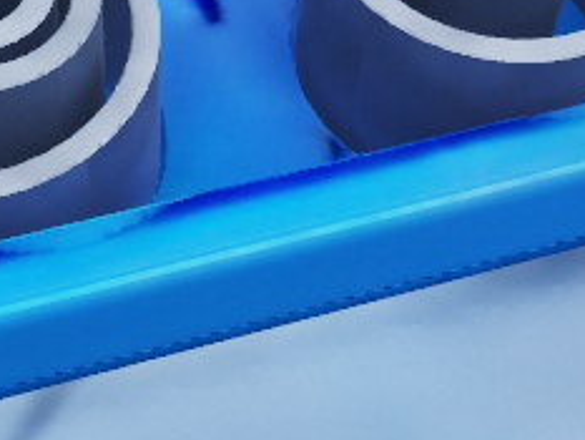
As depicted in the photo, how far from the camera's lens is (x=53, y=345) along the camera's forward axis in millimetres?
321

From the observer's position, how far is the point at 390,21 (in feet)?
1.057

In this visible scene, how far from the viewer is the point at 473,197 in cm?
32.5

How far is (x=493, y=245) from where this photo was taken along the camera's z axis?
0.345m

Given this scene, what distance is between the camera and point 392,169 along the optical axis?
325 millimetres

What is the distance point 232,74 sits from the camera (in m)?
0.369

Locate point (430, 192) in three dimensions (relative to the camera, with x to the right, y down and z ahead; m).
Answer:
(0.026, -0.005, 0.323)

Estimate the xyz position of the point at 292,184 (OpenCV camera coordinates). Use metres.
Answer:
(0.000, -0.007, 0.321)

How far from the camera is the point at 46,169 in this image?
12.00 inches

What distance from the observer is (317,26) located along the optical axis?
34.9 cm

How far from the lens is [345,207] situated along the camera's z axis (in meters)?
0.320

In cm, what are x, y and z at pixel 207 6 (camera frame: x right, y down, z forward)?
(-1.9, -4.8, 37.8)
